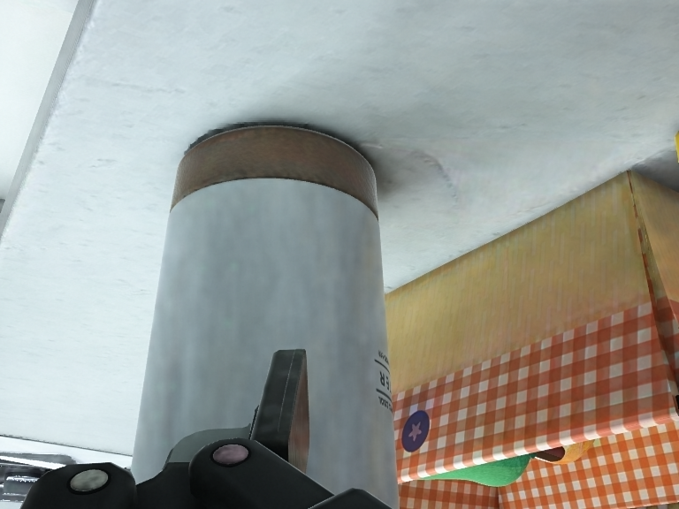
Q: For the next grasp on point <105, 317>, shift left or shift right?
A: left
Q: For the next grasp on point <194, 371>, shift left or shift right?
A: left
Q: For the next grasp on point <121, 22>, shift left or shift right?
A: left
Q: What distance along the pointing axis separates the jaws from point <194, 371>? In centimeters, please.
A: 5.3 centimeters
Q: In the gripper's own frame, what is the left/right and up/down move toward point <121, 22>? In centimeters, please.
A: left 9.9 centimeters / up 6.7 centimeters
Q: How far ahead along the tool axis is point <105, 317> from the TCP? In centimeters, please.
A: 25.3 centimeters
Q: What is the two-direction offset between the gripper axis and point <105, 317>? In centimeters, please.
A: left 17.2 centimeters / down 9.4 centimeters
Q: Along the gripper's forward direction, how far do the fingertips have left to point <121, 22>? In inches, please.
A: 3.0 inches
